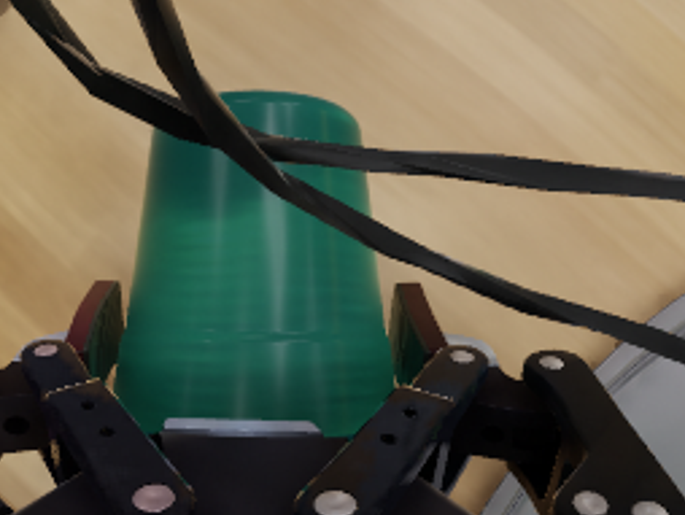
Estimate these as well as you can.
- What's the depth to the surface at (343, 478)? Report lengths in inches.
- About 4 inches.
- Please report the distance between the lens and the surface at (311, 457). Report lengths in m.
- About 0.12 meters.
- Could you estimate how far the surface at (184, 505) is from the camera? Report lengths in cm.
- About 9 centimeters.
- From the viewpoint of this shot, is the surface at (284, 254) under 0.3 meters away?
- Yes.
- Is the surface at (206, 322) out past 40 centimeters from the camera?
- No.
